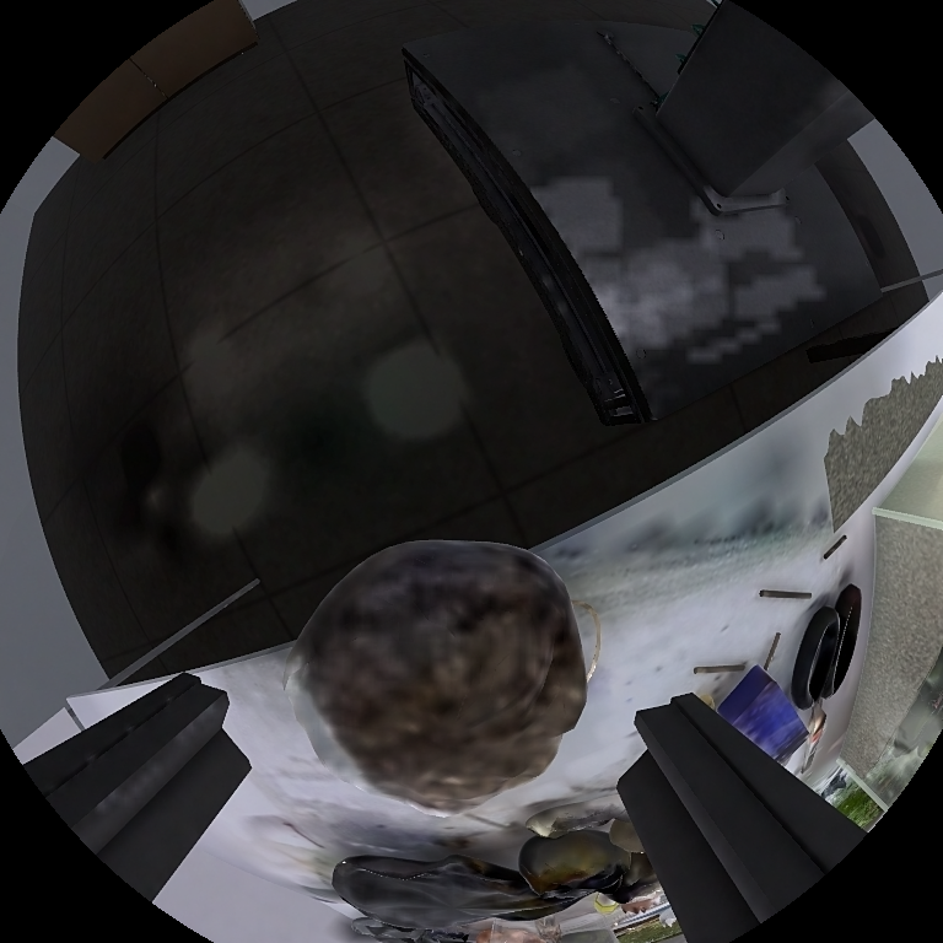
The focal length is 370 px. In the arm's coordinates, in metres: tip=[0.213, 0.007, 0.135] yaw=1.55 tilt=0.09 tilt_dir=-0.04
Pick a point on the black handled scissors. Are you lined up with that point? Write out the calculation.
Black handled scissors: pixel (834, 629)
Spot straight below the gripper: (443, 627)
Offset right in the image ≈ 0.176 m
Offset up in the image ≈ -0.023 m
Image right, in the arm's axes = (cos(yaw), sin(yaw)) = (cos(1.55), sin(1.55)) = (0.021, 1.000)
Image up, in the arm's axes = (-sin(yaw), cos(yaw)) = (-1.000, 0.021)
Move = offset right · image right + offset up · image up = 0.176 · (0.021, 1.000) + (-0.023) · (-1.000, 0.021) = (0.027, 0.176) m
Target = tip + move = (0.213, 0.007) + (0.027, 0.176) = (0.240, 0.183) m
Distance to move = √(0.027² + 0.176²) = 0.178 m
Lined up (within 0.02 m)? 0.178 ≥ 0.02, so no
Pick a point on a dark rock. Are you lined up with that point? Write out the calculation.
Dark rock: pixel (578, 866)
Spot straight below the gripper: (443, 627)
Offset right in the image ≈ 0.057 m
Offset up in the image ≈ -0.123 m
Image right, in the arm's axes = (cos(yaw), sin(yaw)) = (cos(1.55), sin(1.55)) = (0.021, 1.000)
Image up, in the arm's axes = (-sin(yaw), cos(yaw)) = (-1.000, 0.021)
Move = offset right · image right + offset up · image up = 0.057 · (0.021, 1.000) + (-0.123) · (-1.000, 0.021) = (0.124, 0.054) m
Target = tip + move = (0.213, 0.007) + (0.124, 0.054) = (0.337, 0.061) m
Distance to move = √(0.124² + 0.054²) = 0.135 m
Lined up (within 0.02 m)? 0.135 ≥ 0.02, so no
